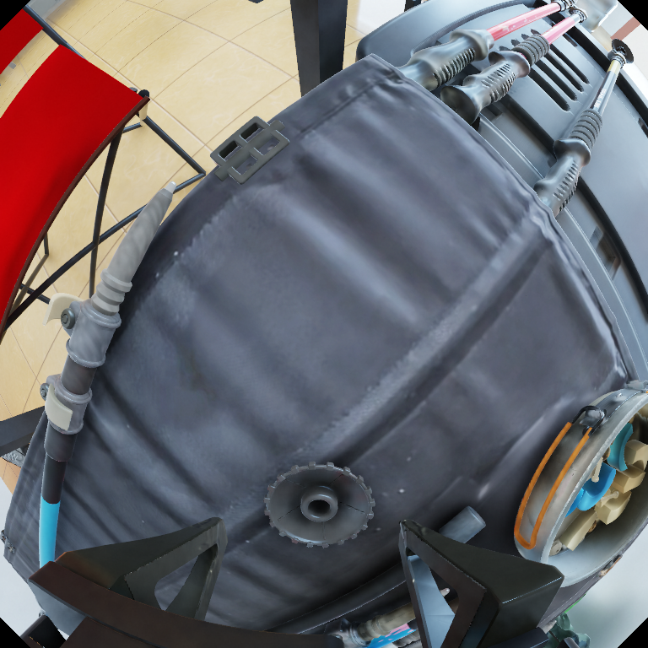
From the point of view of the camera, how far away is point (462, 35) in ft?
0.534

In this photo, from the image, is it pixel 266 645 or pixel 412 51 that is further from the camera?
pixel 412 51

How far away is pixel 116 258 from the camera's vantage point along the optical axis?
0.379 ft

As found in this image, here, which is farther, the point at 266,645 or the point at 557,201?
the point at 557,201

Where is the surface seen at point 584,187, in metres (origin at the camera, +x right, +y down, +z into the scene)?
(0.280, -0.147, 0.214)

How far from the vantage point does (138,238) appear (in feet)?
0.384

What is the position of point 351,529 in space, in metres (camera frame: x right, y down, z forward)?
(0.014, 0.105, 0.129)

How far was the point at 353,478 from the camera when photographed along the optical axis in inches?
4.94

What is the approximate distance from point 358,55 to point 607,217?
1.015ft

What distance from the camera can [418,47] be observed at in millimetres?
192

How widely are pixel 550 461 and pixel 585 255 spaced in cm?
19.4

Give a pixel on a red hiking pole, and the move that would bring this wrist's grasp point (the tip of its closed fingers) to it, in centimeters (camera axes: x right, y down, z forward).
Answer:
[438,70], offset (9.6, -28.9, 6.2)

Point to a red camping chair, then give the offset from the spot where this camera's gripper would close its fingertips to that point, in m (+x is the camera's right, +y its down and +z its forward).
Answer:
(75,94), offset (-0.379, -0.442, 0.147)

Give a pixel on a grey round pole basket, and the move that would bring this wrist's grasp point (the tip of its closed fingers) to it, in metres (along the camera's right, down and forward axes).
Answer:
(334,513), offset (0.010, 0.004, 0.022)

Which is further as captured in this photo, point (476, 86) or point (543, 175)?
point (543, 175)

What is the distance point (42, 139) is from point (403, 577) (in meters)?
0.710

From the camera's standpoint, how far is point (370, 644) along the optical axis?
130 millimetres

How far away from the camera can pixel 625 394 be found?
0.114m

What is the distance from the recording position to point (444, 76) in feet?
0.560

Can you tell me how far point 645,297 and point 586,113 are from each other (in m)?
0.230
